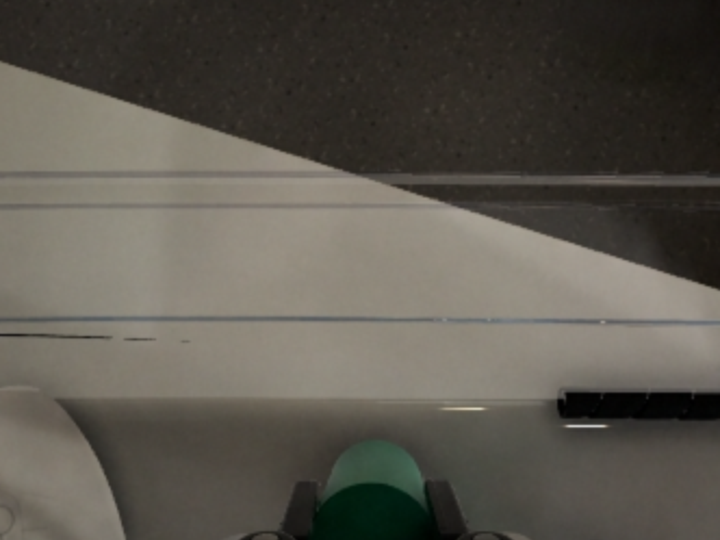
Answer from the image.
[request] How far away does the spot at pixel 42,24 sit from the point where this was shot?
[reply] About 109.0 cm.
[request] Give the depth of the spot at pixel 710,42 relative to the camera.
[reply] 107.0 cm or so.
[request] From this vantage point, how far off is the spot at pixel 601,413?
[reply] Roughly 19.6 cm from the viewpoint.
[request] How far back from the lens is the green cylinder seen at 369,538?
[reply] Close to 13.6 cm.
